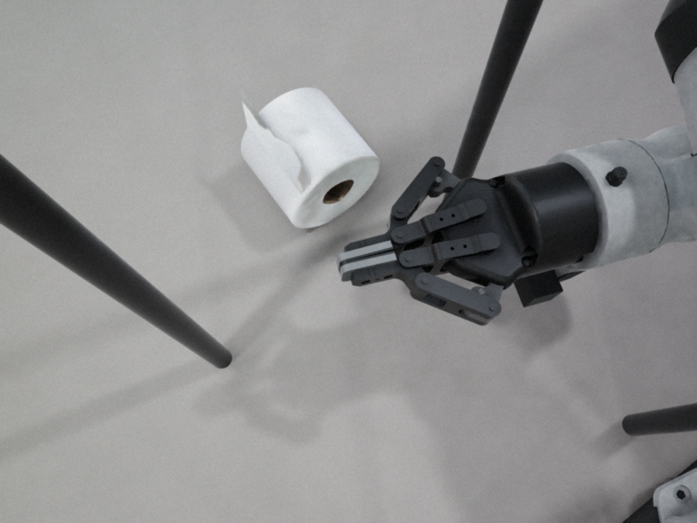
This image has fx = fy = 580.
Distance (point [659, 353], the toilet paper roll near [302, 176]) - 41.9 centimeters
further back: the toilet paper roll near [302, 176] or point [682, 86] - the toilet paper roll near [302, 176]
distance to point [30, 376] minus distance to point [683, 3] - 27.6 centimeters
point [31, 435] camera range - 59.6 centimeters
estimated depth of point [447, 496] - 57.1 centimeters
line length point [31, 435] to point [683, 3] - 67.1 centimeters
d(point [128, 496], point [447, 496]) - 31.7 centimeters
